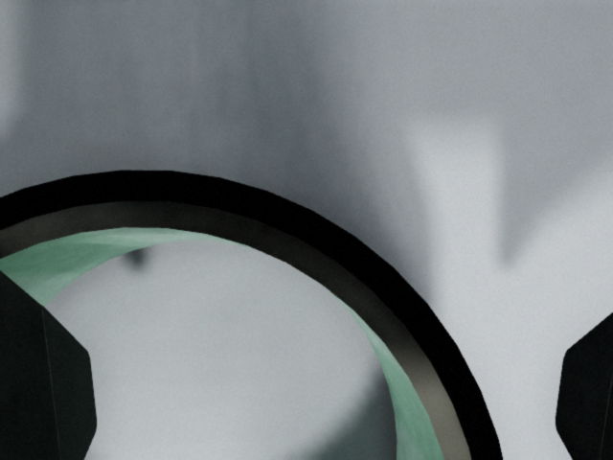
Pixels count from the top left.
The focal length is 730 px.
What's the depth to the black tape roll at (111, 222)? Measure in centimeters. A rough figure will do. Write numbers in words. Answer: Eight centimetres
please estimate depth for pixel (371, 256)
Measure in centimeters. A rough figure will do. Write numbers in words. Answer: Eight centimetres
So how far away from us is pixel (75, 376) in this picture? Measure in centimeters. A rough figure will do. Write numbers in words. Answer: Nine centimetres
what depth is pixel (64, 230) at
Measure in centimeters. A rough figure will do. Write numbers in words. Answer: Eight centimetres
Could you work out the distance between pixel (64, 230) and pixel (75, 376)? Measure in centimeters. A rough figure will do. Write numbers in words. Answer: Two centimetres
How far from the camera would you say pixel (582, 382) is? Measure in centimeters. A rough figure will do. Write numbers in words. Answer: Nine centimetres
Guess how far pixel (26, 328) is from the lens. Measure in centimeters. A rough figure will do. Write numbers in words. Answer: Seven centimetres
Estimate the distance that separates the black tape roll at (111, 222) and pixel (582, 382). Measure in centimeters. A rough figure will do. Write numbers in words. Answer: Six centimetres
